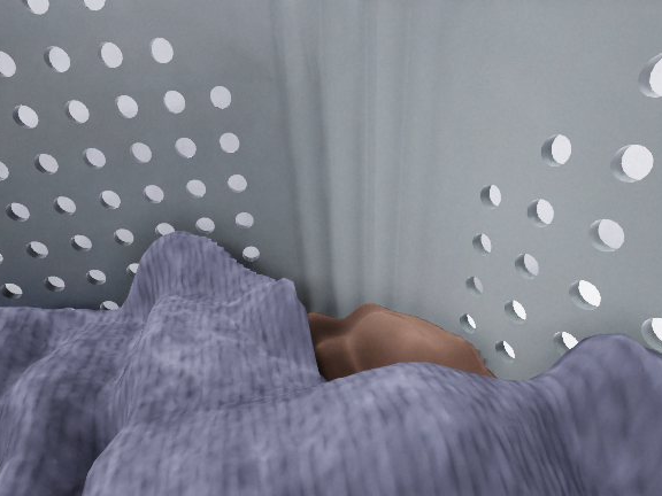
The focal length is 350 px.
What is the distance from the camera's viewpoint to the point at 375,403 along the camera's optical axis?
0.039 metres

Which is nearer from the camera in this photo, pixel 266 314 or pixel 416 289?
pixel 266 314

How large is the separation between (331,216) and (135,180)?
0.049 metres

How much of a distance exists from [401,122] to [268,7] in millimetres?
37

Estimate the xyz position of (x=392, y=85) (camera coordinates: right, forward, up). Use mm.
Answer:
(13, 75, 35)

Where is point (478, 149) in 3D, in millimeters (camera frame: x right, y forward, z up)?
(28, 66, 19)

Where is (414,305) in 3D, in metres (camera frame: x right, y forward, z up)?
(0.022, 0.094, -0.016)

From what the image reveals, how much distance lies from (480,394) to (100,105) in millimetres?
90

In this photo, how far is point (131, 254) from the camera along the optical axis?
0.296 feet

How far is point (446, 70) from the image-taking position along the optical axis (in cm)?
6.8

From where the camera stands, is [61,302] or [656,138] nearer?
[656,138]

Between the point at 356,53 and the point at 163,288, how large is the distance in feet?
0.221

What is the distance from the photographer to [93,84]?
0.073 m

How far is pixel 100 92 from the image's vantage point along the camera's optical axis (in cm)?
7.4

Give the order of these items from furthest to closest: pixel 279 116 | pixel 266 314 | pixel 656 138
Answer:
pixel 279 116
pixel 266 314
pixel 656 138

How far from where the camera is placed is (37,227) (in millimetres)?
83

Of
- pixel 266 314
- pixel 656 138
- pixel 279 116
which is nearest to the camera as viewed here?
pixel 656 138

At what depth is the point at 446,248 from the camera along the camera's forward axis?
8.0 cm

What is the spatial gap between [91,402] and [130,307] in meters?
0.027

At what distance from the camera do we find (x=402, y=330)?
0.267ft

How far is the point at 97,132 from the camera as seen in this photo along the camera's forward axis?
77 mm
